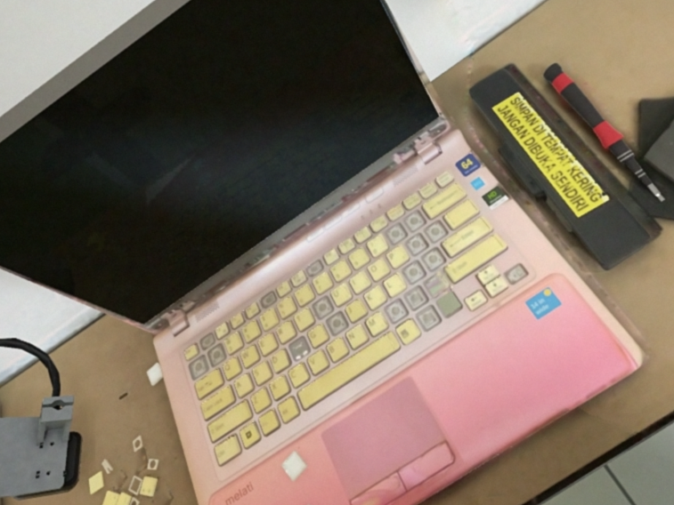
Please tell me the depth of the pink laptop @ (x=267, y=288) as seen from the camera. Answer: 17.0 inches
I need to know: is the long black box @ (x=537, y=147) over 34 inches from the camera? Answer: no
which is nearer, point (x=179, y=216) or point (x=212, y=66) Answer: point (x=212, y=66)
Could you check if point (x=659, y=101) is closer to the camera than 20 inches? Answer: yes
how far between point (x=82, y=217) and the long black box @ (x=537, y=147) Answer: 13.8 inches
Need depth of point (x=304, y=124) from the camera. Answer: 13.7 inches
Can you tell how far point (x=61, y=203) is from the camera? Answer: 12.8 inches
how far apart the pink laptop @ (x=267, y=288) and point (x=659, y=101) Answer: 14.5 inches
